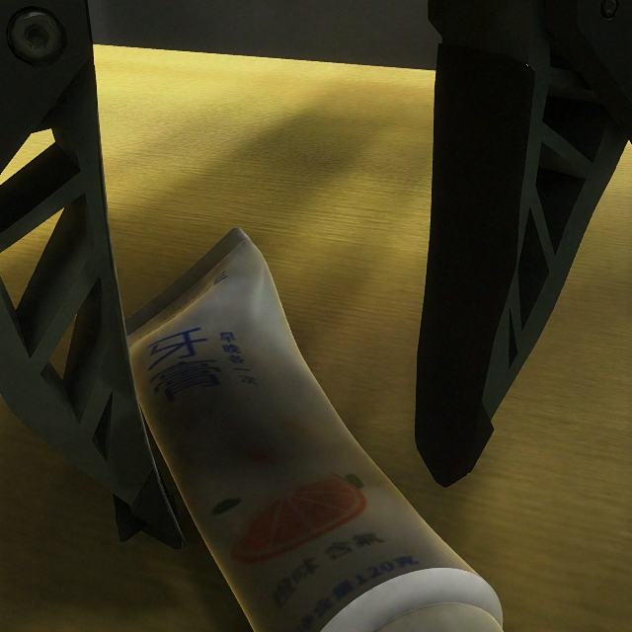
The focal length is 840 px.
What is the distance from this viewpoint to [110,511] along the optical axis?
0.580 ft

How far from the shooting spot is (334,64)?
0.611 meters

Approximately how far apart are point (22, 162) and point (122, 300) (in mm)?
165

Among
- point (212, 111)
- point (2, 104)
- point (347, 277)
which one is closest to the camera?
point (2, 104)

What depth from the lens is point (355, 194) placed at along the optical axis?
358 millimetres

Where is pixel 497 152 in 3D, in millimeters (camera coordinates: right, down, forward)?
(28, -26, 131)

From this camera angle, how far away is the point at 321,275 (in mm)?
284

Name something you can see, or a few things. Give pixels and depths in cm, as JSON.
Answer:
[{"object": "toothpaste tube", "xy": [226, 443], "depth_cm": 15.1}]

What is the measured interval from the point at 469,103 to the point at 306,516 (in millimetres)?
71

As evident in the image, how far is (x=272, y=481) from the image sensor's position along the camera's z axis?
0.140m

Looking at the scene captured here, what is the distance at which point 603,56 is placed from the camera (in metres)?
0.116

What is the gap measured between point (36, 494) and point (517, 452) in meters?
0.109

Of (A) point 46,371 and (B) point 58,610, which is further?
(B) point 58,610

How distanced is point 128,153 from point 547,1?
0.319 m

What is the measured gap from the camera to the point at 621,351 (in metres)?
0.239

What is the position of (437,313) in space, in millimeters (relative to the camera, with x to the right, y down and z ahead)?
(22, 0, 154)

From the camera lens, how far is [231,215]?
13.13 inches

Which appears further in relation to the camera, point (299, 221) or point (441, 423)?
point (299, 221)
